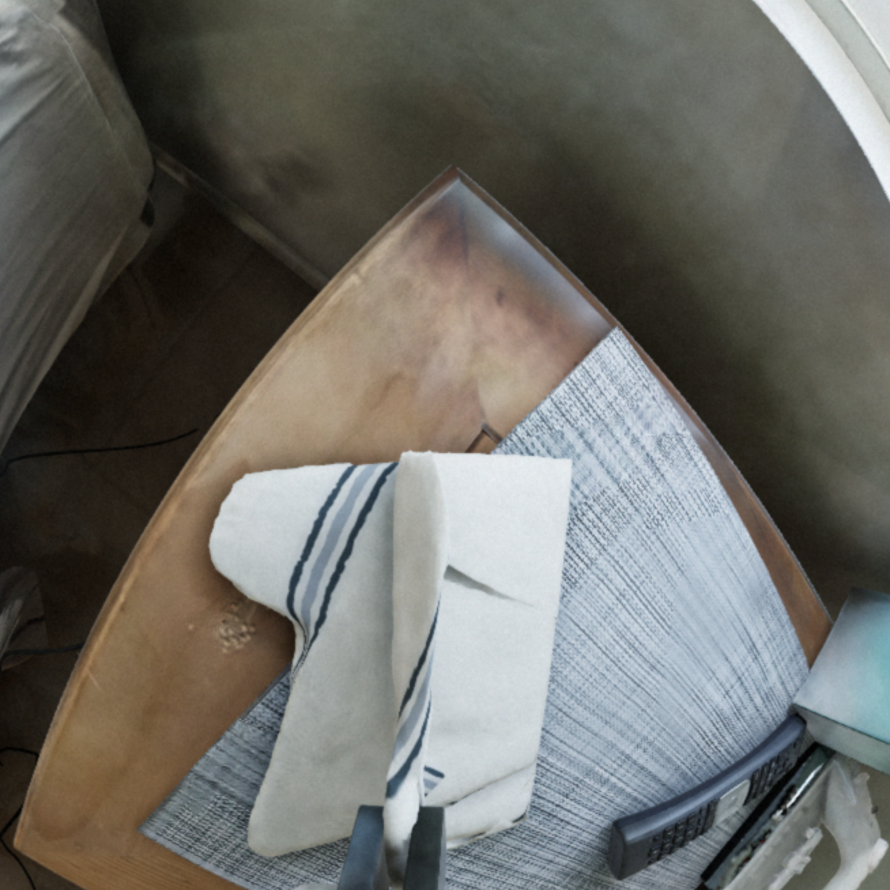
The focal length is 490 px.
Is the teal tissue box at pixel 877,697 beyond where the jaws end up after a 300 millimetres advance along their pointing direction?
nope

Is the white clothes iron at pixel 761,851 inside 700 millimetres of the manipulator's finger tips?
yep

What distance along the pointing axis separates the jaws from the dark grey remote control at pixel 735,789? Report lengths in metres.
roughly 0.136 metres

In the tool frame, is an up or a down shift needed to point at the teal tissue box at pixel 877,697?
down

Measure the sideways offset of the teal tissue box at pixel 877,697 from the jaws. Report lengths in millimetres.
right: 316 millimetres

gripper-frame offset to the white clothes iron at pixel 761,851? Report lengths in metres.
right: 0.276 metres; down: 0.252 metres; forward: 0.158 metres

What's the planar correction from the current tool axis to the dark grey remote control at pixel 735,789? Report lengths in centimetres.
right: 20.0 centimetres; down: 13.5 centimetres

